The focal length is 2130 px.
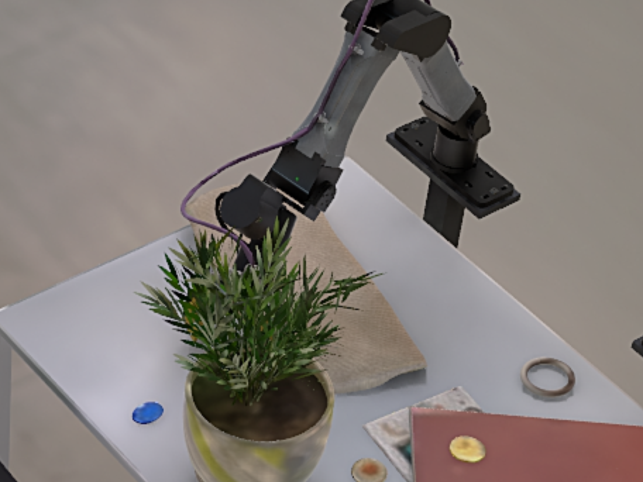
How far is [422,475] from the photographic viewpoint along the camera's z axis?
8.728ft

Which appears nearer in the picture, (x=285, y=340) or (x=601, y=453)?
(x=285, y=340)

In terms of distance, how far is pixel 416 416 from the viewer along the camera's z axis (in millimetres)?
2736

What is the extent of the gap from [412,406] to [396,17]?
504 millimetres

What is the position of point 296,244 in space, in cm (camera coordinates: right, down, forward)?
(-3.4, 0.5, 297.4)

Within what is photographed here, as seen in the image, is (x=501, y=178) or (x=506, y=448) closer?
(x=506, y=448)

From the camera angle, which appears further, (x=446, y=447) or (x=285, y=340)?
(x=446, y=447)

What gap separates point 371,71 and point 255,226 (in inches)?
9.87

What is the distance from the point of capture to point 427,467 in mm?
2672

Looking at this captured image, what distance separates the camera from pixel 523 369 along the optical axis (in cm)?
282.9

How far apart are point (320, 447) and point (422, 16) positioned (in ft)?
1.94

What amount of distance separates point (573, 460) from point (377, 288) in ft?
1.25

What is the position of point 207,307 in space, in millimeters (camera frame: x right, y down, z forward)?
(-130, 76, 2434)

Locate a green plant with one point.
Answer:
(282, 400)

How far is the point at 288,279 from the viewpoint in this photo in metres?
2.56

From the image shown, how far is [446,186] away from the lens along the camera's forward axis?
309.1 centimetres

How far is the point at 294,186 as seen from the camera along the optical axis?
9.127 feet

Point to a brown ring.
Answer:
(563, 389)

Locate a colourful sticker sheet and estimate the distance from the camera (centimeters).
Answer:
(394, 439), 272.2 centimeters

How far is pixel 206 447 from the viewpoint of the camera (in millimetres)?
2520
